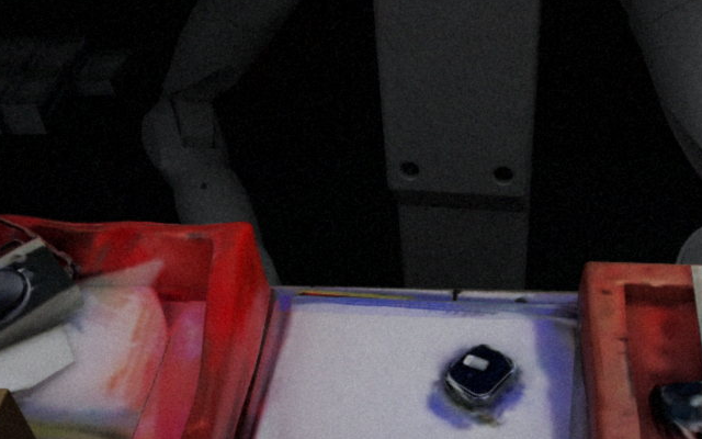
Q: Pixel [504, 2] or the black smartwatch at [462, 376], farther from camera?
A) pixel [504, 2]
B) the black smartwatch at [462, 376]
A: A
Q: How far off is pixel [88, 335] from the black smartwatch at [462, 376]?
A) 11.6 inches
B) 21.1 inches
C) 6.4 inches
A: A
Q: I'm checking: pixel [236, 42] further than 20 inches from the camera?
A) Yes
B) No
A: A
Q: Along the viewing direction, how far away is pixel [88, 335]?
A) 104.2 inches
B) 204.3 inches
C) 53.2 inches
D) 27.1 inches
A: D
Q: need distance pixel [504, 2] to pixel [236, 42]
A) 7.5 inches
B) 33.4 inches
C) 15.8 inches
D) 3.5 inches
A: C
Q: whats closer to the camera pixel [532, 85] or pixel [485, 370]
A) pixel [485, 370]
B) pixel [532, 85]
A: A
